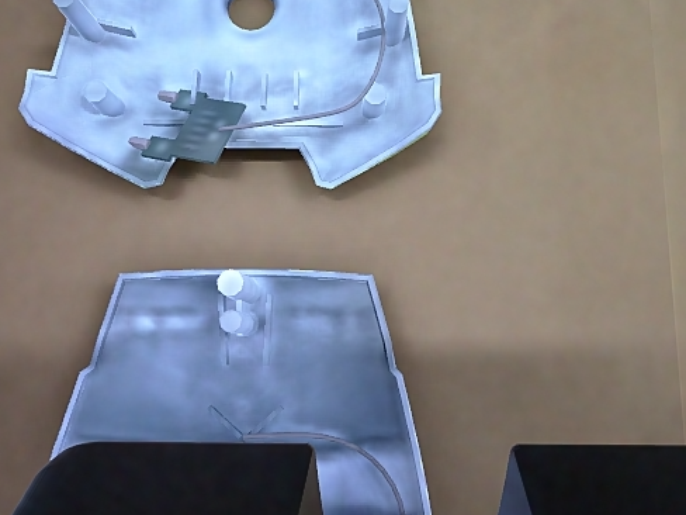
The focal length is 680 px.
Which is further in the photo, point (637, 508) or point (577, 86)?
point (577, 86)

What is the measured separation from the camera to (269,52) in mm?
195

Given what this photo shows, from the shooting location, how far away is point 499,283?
0.621 ft

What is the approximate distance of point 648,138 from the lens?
0.637ft

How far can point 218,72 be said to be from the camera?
0.194m

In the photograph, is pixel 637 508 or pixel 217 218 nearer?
pixel 637 508

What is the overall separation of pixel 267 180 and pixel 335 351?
0.055 meters

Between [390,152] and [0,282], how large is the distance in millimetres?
112

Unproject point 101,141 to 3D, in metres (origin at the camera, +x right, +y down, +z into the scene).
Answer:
(-0.062, -0.030, 0.179)

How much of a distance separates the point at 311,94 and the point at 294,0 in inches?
1.19

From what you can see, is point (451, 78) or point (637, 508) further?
point (451, 78)

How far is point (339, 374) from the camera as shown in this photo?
0.169 meters

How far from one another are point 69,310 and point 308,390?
7.1 centimetres

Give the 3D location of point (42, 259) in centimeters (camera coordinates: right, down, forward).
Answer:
(-8.2, 0.0, 19.2)

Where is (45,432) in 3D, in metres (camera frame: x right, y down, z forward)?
(-0.077, 0.045, 0.186)

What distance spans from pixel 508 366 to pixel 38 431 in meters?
0.126

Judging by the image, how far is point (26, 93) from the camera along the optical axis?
0.561 feet

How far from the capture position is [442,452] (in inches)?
7.24

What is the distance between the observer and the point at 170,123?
0.186 m

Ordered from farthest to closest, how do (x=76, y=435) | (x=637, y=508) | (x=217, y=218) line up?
(x=217, y=218)
(x=76, y=435)
(x=637, y=508)

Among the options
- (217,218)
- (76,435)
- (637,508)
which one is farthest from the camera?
(217,218)

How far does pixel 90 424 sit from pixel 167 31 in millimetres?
108

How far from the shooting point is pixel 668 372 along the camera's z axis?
0.186 metres
